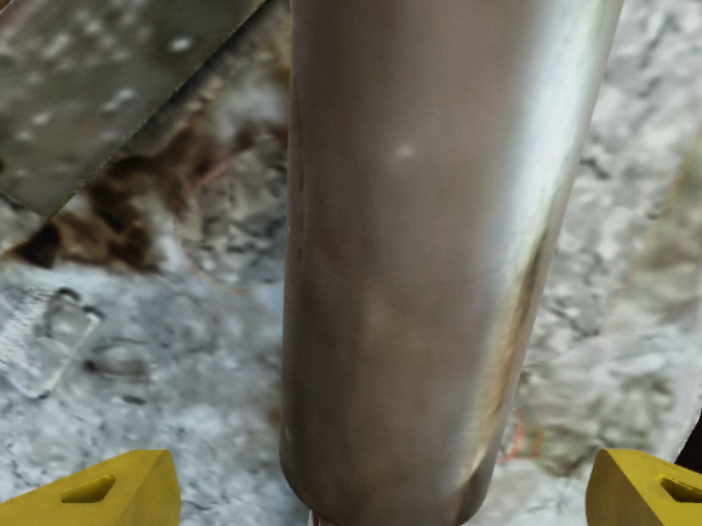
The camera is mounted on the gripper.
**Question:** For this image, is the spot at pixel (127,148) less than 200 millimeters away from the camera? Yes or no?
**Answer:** Yes.

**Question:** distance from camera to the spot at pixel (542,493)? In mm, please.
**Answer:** 185 millimeters.

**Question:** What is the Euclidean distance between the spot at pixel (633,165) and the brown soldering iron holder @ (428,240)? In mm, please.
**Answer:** 68 millimeters.

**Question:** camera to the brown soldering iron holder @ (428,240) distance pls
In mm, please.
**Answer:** 87 millimeters.

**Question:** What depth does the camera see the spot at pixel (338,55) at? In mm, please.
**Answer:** 81 millimeters.

